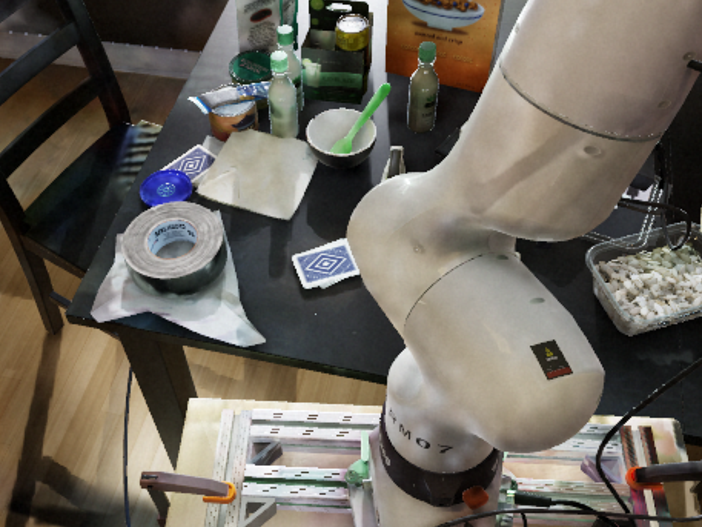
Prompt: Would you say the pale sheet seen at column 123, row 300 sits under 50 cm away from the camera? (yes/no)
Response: no

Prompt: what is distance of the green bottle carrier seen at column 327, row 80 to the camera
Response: 140.7 cm

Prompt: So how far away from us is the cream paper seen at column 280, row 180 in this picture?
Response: 130.3 cm

